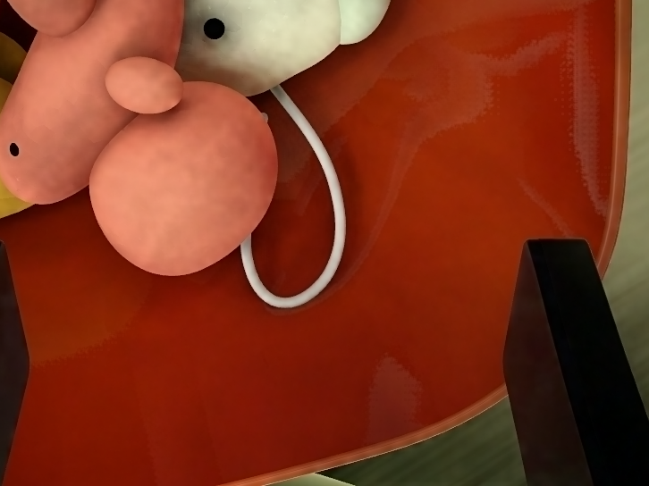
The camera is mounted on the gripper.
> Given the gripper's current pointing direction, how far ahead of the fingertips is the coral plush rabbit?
About 5.2 centimeters along the axis.
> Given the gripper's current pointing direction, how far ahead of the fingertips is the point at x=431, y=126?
About 7.1 centimeters along the axis.
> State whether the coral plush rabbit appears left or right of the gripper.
Confirmed: left.
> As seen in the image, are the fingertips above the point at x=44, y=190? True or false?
False.
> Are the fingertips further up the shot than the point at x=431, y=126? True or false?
False.
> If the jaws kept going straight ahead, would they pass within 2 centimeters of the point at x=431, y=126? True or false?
false
